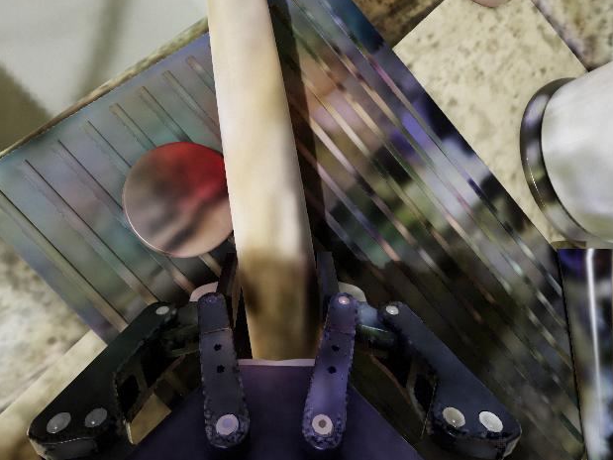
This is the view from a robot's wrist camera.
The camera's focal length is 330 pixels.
[request] At what distance from the camera does the dark utensil @ x=598, y=410 appear?
[reply] 26.6 centimetres
[request] Let me check the distance from the round lid @ x=172, y=181 to the rolling pin @ x=265, y=115.
[reply] 6.8 centimetres
[request] What's the spatial distance between the spot at pixel x=388, y=113 and the dark utensil @ x=598, y=410?
[reply] 26.8 centimetres
[request] What is the distance between the camera and the rolling pin @ x=265, y=115?
[reply] 15.8 centimetres
[request] Compare the depth of the round lid @ x=172, y=181 and the spot at pixel x=582, y=81; which is closer to the camera?
[reply] the round lid @ x=172, y=181
